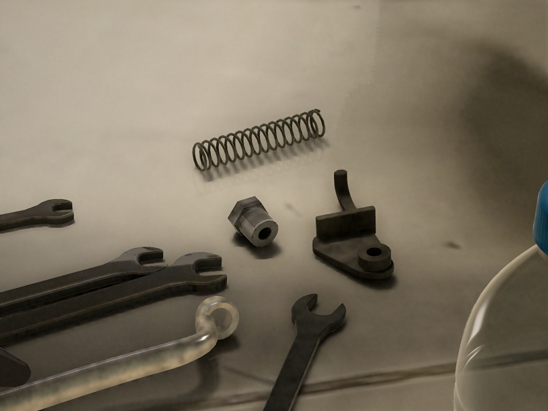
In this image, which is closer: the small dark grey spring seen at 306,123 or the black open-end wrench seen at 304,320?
the black open-end wrench

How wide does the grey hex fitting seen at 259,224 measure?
approximately 1.4 centimetres

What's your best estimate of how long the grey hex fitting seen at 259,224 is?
approximately 2.1 centimetres

